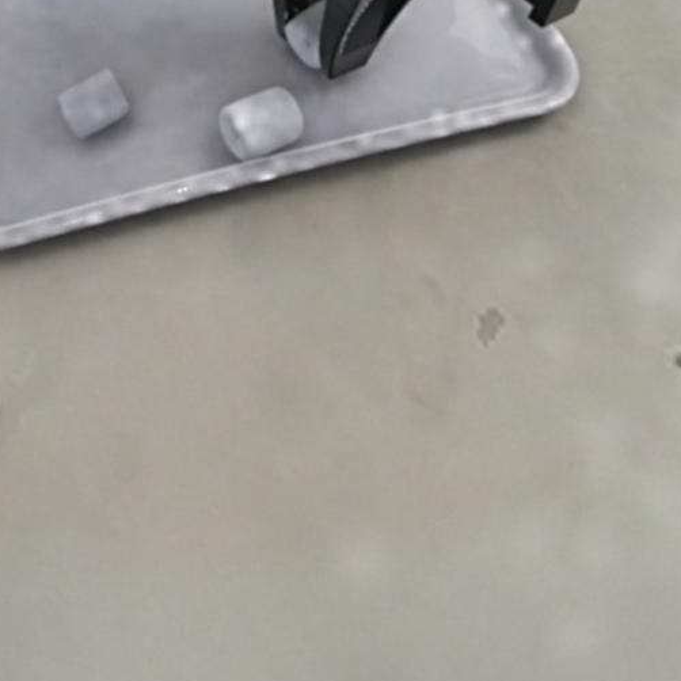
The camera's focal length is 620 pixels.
Question: Depth estimate for the spot at pixel (49,676), please. Use inches.
Answer: 6.4 inches

Question: Is it the case that the spot at pixel (182,68) lies farther from the camera than the spot at pixel (94,520)? Yes or no?
Answer: yes

Question: what is distance of the spot at pixel (611,293) to the camera
Use inches.
Answer: 8.2 inches

Question: Estimate depth: the spot at pixel (522,261). Use inches.
Answer: 8.3 inches

Question: How far off is the spot at pixel (440,383) from whoever took this picture in inches?
Answer: 7.7 inches

Question: What distance is the spot at pixel (339,659) from the camera at in inches?
Answer: 6.7 inches

Question: need distance the spot at pixel (49,676) to the spot at pixel (182,68)
Use inches.
Answer: 9.0 inches

